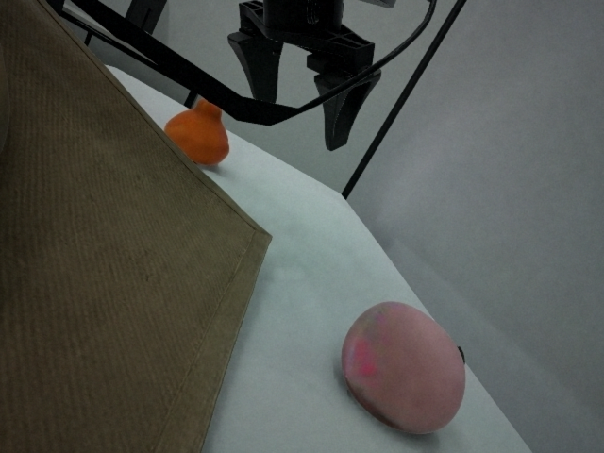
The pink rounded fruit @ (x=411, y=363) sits 198 mm from the camera.
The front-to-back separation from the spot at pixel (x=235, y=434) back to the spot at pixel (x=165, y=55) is 72 mm.
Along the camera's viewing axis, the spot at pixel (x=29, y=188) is 156 mm out.
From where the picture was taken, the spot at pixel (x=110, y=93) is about 265 mm away.
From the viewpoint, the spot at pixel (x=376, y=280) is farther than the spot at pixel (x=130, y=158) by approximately 225 mm.
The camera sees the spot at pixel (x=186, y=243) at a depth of 222 mm.
